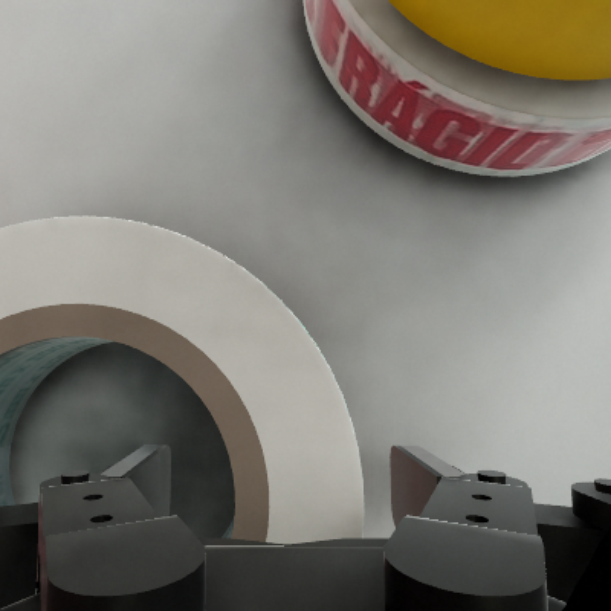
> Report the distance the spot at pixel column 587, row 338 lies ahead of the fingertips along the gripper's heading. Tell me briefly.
22 mm or so.
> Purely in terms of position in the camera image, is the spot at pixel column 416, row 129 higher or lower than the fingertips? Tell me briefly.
The spot at pixel column 416, row 129 is higher in the camera image.
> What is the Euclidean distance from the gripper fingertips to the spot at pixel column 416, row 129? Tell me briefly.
roughly 115 mm
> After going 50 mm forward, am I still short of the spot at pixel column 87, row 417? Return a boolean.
false
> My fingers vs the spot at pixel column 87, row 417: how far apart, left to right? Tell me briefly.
I'd say 64 mm left.
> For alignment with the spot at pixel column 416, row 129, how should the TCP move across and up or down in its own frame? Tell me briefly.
Go 43 mm right and 107 mm up.
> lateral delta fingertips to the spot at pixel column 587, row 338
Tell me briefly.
That's 103 mm right.
